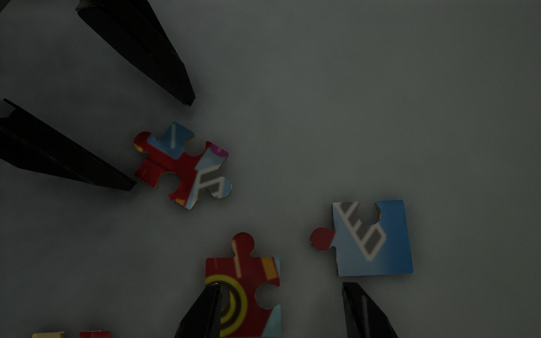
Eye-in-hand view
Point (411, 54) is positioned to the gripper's right.
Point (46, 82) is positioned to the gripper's left.
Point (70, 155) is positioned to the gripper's left.
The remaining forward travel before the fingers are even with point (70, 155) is 1.0 in.
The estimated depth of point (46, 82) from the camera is 7.2 in.
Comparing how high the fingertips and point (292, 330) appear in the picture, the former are higher.
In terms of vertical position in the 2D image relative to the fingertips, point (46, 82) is further up.
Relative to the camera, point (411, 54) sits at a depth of 7.3 in.
